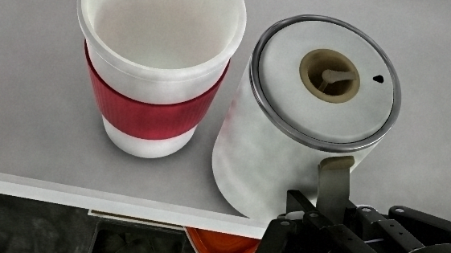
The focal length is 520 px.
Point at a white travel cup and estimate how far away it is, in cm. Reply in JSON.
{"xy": [190, 15], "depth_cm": 34.5}
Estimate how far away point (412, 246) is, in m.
0.24
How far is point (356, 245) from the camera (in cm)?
23.8
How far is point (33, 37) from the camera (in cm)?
40.4
